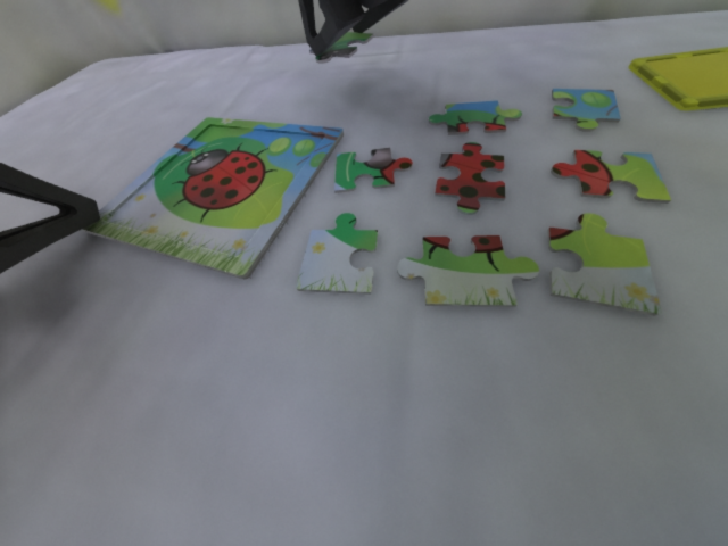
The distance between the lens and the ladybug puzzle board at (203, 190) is 0.195 m.
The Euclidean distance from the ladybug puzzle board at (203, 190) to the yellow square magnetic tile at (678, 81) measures 0.361 m.
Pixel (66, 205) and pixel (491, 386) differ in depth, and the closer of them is pixel (491, 386).
